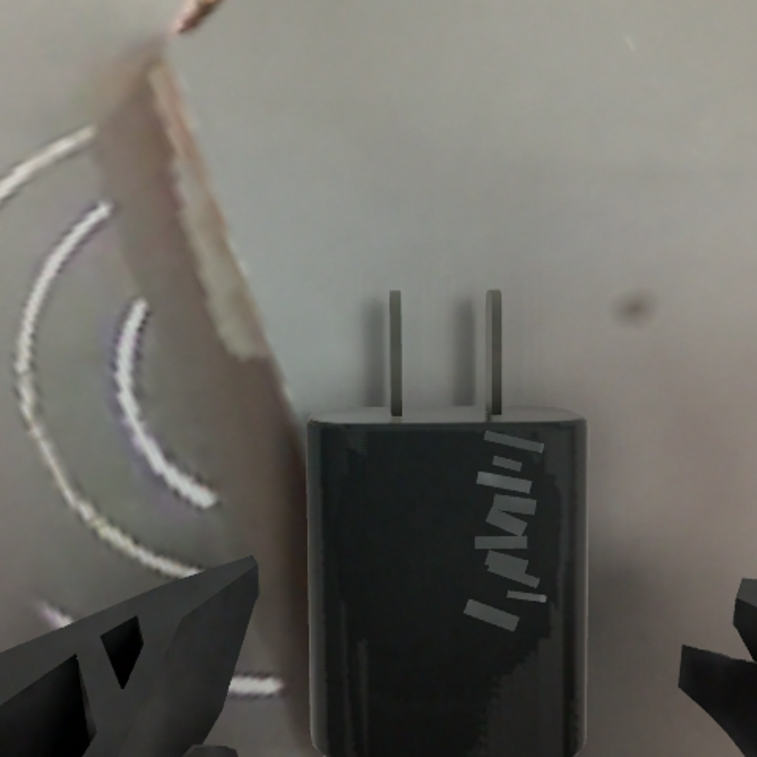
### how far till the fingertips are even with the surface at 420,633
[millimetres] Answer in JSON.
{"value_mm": 6}

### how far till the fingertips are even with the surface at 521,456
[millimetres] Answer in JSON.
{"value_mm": 12}

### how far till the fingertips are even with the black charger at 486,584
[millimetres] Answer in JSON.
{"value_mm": 8}

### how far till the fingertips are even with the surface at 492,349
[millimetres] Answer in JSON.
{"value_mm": 22}

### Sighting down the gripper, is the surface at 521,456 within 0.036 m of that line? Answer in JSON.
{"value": true}

